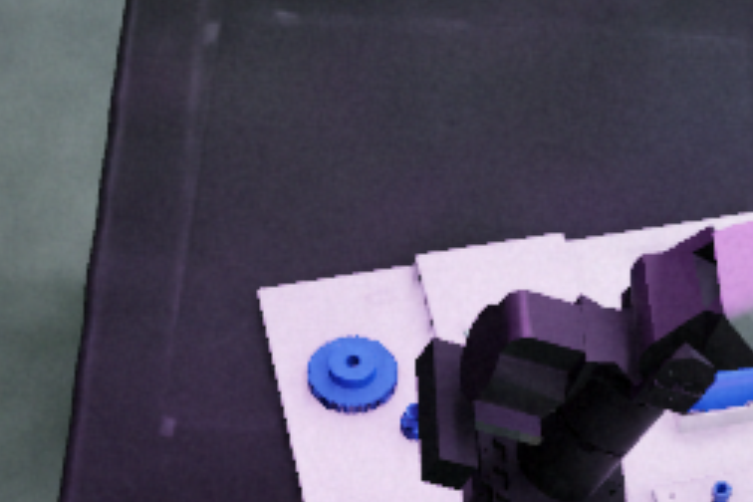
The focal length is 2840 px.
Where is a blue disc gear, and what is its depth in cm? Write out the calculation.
Position in the image: (348, 375)
Endpoints: (307, 375), (396, 375)
Apparent size = 396 - 307 = 89 px
Physical size: about 6.0 cm
Distance from the camera = focal length * physical size / apparent size = 2840 * 6.0 / 89 = 191.5 cm
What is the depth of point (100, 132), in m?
3.066
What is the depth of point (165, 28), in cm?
213.8
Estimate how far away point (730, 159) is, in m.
2.084
